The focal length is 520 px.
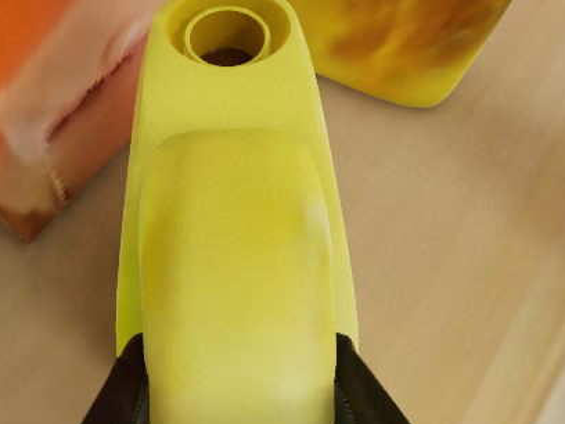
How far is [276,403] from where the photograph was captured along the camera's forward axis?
82 mm

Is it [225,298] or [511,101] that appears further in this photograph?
[511,101]

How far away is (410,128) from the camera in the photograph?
0.39m

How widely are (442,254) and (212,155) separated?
0.26 metres

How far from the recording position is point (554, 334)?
0.33 m

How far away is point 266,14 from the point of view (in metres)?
0.17

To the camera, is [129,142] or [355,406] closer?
[355,406]

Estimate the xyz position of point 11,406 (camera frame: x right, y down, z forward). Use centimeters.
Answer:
(-15.2, 11.0, 27.7)

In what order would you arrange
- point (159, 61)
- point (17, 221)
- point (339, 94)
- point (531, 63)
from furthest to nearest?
point (531, 63) → point (339, 94) → point (17, 221) → point (159, 61)

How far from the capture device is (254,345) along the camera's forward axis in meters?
0.08

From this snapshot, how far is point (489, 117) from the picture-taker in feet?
1.30

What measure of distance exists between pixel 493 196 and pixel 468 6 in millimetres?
126

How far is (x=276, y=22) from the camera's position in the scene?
0.555 feet

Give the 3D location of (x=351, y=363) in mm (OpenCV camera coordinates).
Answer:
(11, 25, 91)

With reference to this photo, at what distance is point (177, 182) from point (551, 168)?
1.116 ft

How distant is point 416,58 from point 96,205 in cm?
22.9

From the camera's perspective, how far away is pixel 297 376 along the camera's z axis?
83 mm
